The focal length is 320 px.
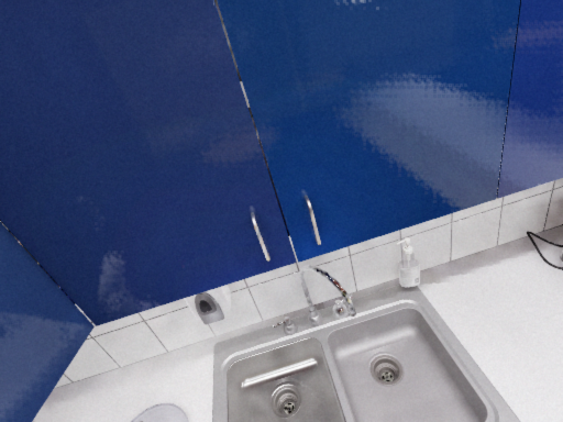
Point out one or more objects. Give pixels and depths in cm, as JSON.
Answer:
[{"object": "grey wall fixture", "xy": [216, 314], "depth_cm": 107.6}, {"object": "soap bottle", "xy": [411, 276], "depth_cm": 120.8}]

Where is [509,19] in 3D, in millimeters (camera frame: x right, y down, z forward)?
(363, -305, 504)

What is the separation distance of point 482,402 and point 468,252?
1.923 feet

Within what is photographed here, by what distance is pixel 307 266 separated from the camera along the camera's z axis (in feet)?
3.342

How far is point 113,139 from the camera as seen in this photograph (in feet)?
1.626

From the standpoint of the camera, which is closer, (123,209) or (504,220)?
(123,209)

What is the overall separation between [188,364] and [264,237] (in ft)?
2.802

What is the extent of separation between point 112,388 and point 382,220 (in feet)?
3.993

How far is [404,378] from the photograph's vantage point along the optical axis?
1.098 m

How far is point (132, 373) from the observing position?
125.1cm

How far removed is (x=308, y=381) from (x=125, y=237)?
0.913m

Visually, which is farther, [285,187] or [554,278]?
[554,278]

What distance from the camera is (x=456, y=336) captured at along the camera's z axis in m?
1.039

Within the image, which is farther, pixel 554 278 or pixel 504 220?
pixel 504 220

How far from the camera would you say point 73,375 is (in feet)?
4.145

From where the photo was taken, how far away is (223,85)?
0.483 meters

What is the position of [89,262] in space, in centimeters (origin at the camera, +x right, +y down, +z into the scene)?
(-36.2, 9.7, 59.8)

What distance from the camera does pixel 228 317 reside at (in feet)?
4.097
